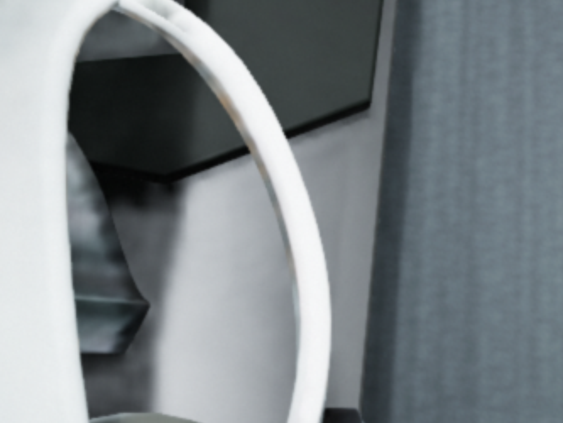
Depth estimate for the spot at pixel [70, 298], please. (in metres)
Roughly 0.135 metres
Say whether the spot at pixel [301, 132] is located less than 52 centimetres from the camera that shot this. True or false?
True
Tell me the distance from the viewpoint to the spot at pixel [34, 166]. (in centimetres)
Roughly 13.5 centimetres
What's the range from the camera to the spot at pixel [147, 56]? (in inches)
Roughly 8.8 inches
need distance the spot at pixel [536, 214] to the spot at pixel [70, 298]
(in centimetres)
Roughly 104.5 centimetres
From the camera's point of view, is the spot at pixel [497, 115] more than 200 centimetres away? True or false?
False
